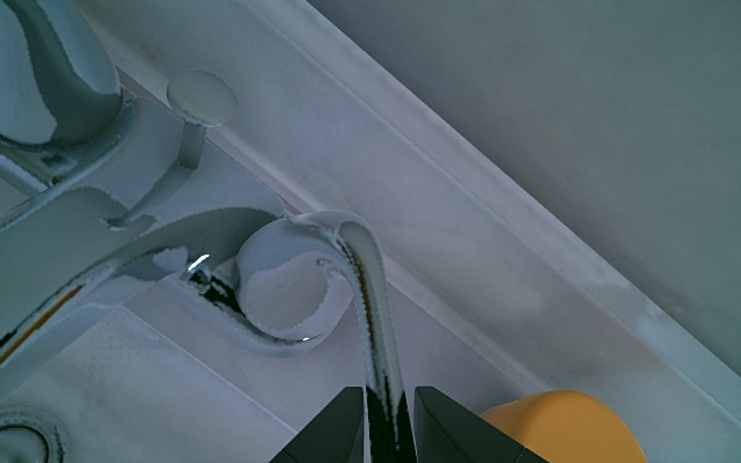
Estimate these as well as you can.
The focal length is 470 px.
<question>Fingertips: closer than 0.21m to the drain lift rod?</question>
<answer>yep</answer>
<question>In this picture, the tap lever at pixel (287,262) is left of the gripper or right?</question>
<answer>left</answer>
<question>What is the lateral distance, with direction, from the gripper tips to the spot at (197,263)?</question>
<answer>left by 0.059m</answer>
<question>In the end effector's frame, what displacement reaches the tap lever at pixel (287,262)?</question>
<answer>left by 0.026m, then up by 0.027m, then forward by 0.032m</answer>
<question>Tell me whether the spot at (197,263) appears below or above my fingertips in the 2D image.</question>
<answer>above</answer>
